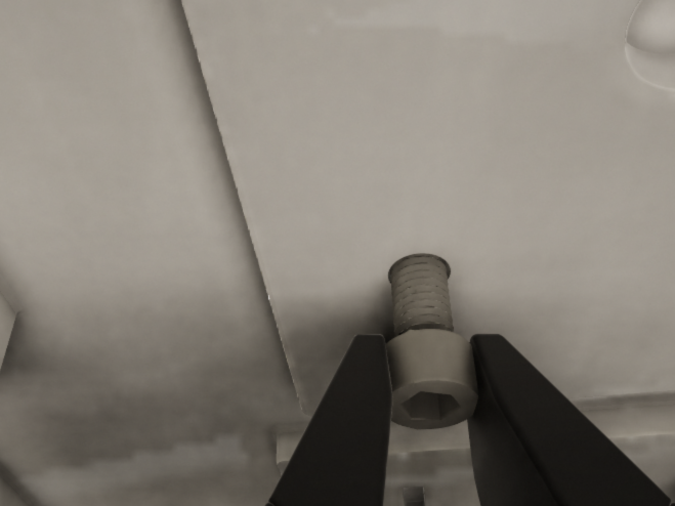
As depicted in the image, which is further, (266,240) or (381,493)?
(266,240)

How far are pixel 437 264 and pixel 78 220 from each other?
0.175 feet

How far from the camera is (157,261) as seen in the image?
0.125m

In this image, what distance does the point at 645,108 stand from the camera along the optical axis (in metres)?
0.095

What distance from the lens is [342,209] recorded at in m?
0.106

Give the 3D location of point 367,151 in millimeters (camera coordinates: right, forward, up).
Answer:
(4, 99, 13)

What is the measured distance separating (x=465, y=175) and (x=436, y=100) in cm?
1.3

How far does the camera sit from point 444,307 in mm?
110

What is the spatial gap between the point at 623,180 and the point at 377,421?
0.046 meters

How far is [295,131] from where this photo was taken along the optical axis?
0.096 meters

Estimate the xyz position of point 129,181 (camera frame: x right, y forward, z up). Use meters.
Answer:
(-0.029, 0.112, 0.010)

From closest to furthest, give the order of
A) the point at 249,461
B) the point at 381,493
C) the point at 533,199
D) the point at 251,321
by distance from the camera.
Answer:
the point at 381,493
the point at 533,199
the point at 251,321
the point at 249,461

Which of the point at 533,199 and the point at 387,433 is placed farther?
the point at 533,199

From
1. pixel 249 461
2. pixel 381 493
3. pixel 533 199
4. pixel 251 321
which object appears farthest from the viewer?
pixel 249 461

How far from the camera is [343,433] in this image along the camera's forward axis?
84mm

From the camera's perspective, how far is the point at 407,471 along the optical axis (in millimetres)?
165

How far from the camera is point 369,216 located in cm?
10.8

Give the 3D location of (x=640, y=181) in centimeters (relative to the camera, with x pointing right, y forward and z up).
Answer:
(3.9, 10.4, 0.9)

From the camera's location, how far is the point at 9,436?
0.166m

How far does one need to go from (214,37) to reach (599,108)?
0.045 metres

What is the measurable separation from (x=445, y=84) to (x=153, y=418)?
3.98 inches

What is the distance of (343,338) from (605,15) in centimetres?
6.4

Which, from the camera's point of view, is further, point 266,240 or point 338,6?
point 266,240
